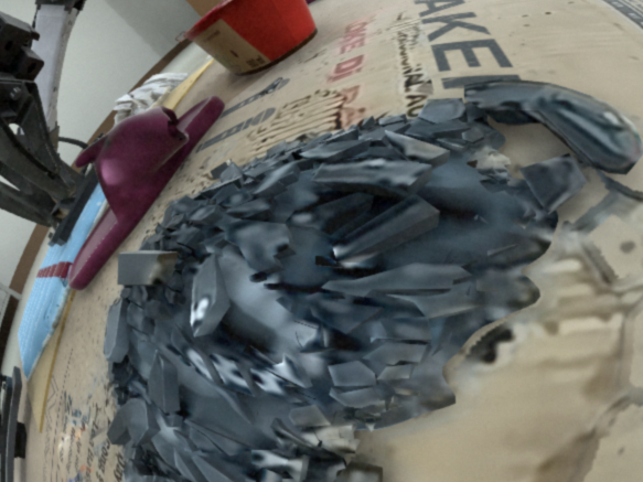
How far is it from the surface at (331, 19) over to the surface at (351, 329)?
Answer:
32.0 cm.
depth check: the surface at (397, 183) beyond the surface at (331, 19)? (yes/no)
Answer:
No.
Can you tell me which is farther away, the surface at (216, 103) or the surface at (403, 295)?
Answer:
The surface at (216, 103).
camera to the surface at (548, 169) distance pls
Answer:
6.3 cm.
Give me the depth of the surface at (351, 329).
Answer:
6.6 cm.
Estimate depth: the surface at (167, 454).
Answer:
6.9 cm.
